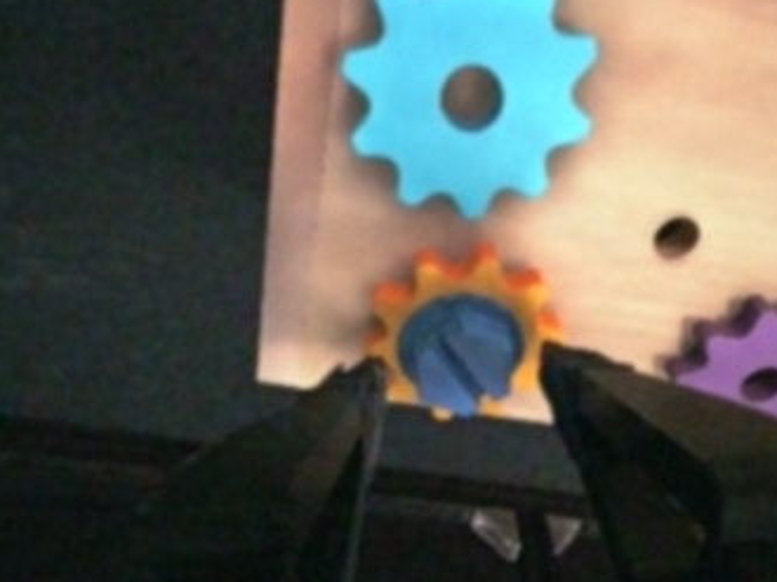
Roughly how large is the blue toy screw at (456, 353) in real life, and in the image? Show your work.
Actual span: about 3.4 cm
Edges: (407, 379), (520, 322)
Apparent span = sqrt((520 - 407)^2 + (379 - 322)^2) = 127 px
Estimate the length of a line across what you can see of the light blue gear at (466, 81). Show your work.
Actual span: about 5.2 cm
Edges: (351, 46), (590, 120)
Apparent span = sqrt((590 - 351)^2 + (120 - 46)^2) = 250 px
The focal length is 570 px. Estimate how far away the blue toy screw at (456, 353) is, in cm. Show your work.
Depth = focal length * actual span / apparent span = 570 * 3.4 / 127 = 15.3 cm
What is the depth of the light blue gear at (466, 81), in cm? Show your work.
Depth = focal length * actual span / apparent span = 570 * 5.2 / 250 = 11.9 cm
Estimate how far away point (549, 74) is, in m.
0.12
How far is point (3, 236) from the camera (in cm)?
27.1
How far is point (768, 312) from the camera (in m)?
0.15
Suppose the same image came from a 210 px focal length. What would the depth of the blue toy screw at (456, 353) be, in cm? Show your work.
Depth = focal length * actual span / apparent span = 210 * 3.4 / 127 = 5.6 cm
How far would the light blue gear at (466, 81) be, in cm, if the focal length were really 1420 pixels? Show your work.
Depth = focal length * actual span / apparent span = 1420 * 5.2 / 250 = 29.5 cm
